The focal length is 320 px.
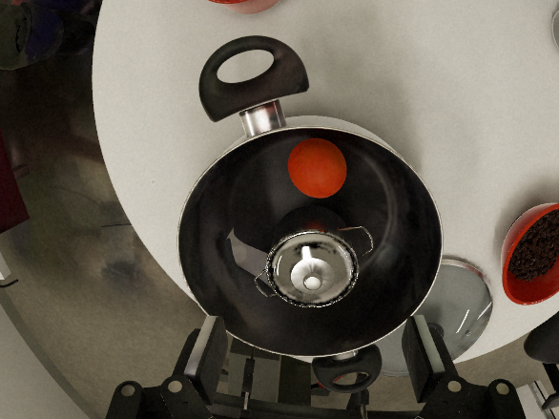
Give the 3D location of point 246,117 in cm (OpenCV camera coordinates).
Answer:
(-2.6, -6.9, 23.1)

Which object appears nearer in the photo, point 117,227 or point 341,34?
point 341,34

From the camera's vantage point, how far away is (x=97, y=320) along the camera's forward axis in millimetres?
1574

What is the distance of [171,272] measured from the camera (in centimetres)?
42.9

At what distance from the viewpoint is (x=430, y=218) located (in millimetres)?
272

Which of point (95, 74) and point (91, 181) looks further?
point (91, 181)

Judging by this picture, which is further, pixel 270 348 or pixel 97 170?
pixel 97 170

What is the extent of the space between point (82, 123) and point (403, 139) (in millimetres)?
1290

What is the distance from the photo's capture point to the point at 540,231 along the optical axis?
0.318 m

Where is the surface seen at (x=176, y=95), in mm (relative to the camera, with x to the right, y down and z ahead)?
(-119, -129, 333)

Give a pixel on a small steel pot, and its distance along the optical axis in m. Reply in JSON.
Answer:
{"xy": [320, 222], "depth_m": 0.311}

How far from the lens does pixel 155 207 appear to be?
39.1 cm

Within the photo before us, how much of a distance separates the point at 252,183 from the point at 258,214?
38 mm

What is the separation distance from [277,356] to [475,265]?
996mm

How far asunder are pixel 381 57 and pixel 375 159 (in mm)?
112

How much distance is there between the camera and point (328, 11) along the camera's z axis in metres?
0.282

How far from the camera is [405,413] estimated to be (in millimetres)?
453

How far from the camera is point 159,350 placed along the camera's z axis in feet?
5.265
